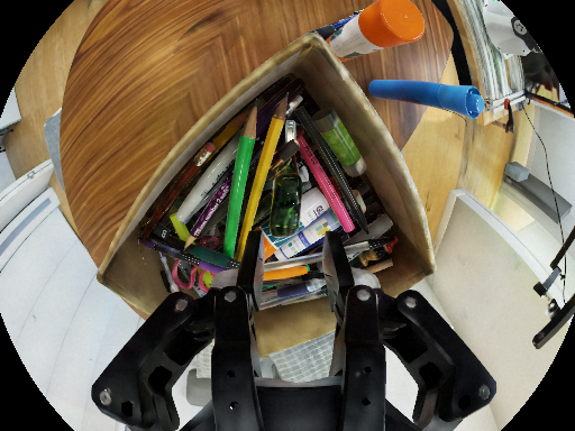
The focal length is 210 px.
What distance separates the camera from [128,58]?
119mm

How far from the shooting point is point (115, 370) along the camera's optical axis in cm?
3.7

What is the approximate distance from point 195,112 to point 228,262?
13.7cm

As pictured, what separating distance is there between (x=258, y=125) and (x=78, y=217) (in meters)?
0.313

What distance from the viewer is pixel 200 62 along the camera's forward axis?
0.453ft

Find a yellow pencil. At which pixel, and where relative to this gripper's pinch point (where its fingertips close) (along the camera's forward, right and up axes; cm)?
(263, 167), offset (1.1, -1.8, 4.5)

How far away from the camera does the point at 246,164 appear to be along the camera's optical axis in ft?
0.409

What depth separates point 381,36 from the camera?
0.069 m

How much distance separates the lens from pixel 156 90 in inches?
5.68

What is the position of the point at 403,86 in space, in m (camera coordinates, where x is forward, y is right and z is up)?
(0.111, 0.081, 0.090)

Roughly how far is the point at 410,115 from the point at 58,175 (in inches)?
49.08

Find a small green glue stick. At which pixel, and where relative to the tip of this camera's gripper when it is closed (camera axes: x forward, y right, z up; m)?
(348,158), offset (0.036, 0.044, 0.059)

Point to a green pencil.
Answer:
(248, 138)

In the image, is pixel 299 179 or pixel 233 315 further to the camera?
pixel 299 179

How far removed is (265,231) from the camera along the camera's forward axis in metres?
0.177

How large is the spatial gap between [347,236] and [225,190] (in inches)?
4.45

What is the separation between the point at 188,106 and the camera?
0.159 meters

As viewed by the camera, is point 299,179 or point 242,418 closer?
point 242,418

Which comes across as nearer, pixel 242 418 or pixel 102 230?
pixel 242 418

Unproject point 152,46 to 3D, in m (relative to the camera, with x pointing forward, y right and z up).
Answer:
(0.119, -0.125, 0.157)
